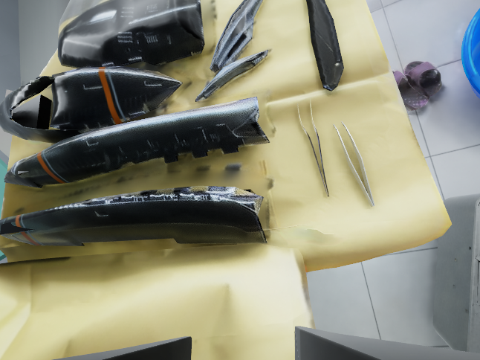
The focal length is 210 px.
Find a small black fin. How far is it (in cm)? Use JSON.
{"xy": [325, 24], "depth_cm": 24.6}
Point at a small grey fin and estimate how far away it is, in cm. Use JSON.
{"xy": [241, 63], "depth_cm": 24.8}
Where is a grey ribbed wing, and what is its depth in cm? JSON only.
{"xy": [228, 40], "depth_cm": 25.5}
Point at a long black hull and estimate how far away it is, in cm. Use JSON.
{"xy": [102, 223], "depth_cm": 21.2}
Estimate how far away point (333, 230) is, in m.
0.202
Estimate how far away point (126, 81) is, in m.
0.231
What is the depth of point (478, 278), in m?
0.555
